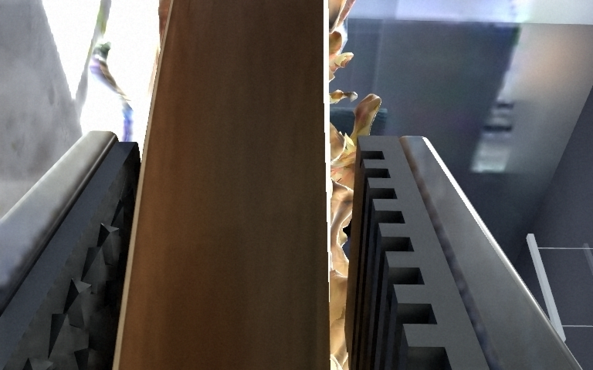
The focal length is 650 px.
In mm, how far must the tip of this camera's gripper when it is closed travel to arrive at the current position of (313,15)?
25

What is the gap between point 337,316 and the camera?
0.638m

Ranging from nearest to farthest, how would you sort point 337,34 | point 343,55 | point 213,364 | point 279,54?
1. point 213,364
2. point 279,54
3. point 343,55
4. point 337,34

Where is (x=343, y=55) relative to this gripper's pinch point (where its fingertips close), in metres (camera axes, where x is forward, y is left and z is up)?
(0.984, -0.081, 0.215)

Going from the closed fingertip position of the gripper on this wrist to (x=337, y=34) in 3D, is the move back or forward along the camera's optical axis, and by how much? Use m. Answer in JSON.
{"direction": "forward", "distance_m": 1.063}

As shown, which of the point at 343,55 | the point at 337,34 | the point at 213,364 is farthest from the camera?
the point at 337,34

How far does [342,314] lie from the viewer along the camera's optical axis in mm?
633

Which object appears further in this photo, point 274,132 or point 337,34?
point 337,34

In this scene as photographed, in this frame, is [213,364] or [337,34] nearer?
[213,364]

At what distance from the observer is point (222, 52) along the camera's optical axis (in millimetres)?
67

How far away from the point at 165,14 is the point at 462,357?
2.088ft

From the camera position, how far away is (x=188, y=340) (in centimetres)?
4.7

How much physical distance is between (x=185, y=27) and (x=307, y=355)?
3.9 centimetres

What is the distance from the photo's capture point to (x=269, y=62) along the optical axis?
66mm

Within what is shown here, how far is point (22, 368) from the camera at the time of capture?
0.122 feet

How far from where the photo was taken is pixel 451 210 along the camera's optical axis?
5.1 centimetres

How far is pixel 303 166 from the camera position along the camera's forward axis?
0.190ft

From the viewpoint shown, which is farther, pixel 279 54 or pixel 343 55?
pixel 343 55

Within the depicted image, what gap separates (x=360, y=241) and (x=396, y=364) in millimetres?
20

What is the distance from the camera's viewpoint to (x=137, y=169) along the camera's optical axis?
0.206 ft

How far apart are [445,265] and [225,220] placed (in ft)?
0.063

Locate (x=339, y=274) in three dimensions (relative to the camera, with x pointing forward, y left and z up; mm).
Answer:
(733, -48, -100)

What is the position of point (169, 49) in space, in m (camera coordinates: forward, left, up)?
(0.068, 0.013, 0.014)

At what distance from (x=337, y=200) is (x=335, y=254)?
0.079m

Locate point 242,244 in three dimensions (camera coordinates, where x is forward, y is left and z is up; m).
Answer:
(0.053, 0.004, -0.005)

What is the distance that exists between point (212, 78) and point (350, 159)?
91.0 cm
